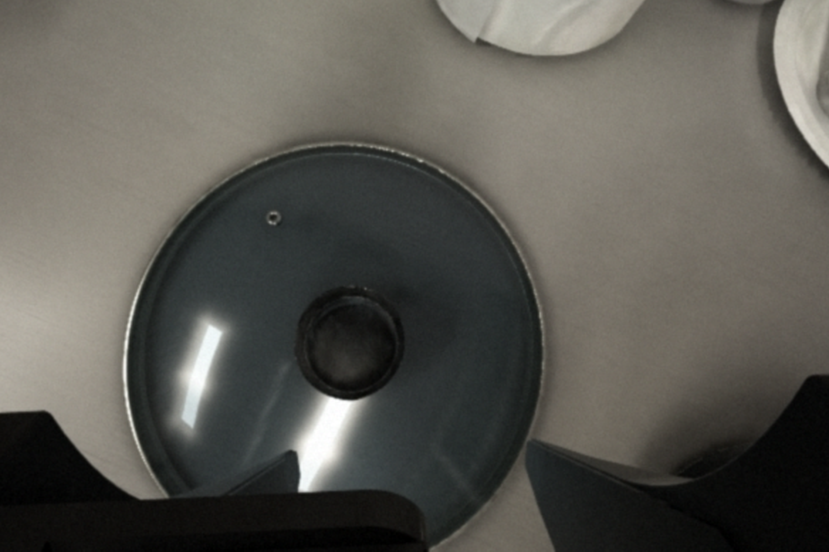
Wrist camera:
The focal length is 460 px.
Distance of the spot at (142, 451) from the gripper fingertips in cm? Use a full sentence. Right now, the spot at (142, 451) is 17.5 cm from the gripper tips.
Distance of the spot at (665, 297) from the gripper fingertips in cm? Use a full sentence. Right now, the spot at (665, 297) is 24.9 cm from the gripper tips.
Distance of the spot at (640, 73) from the gripper fingertips in cm? Use a full sentence. Right now, the spot at (640, 73) is 33.4 cm from the gripper tips.
